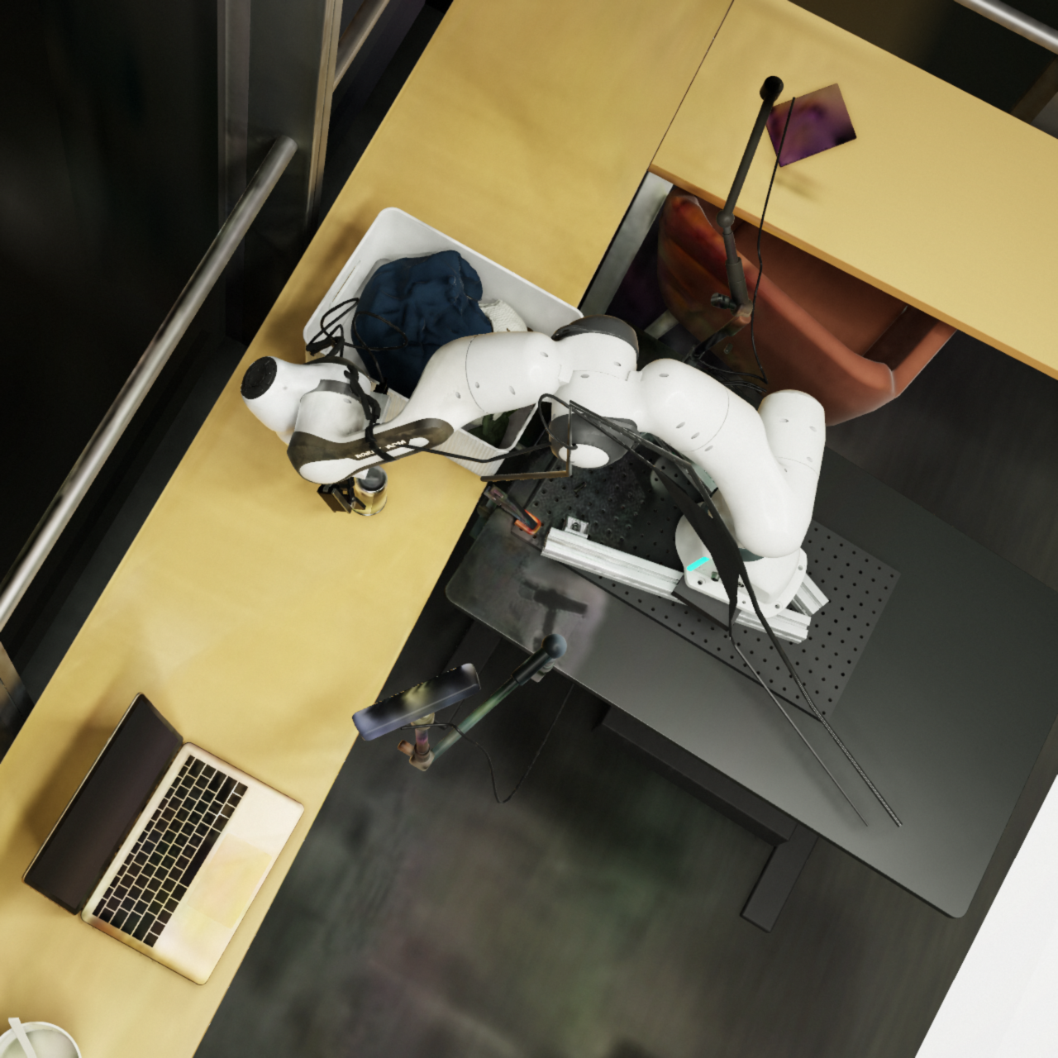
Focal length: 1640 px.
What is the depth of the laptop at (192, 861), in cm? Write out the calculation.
Real span ≈ 30.2 cm
Opposite edges: (140, 952), (244, 772)
Span in pixels = √((244 − 140)² + (952 − 772)²) = 208 px
Distance = focal length × real span ÷ span in pixels = 1640 × 30.2 ÷ 208 = 238.1 cm
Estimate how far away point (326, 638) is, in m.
2.619
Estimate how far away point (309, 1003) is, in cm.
316.2
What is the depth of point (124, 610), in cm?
257.7
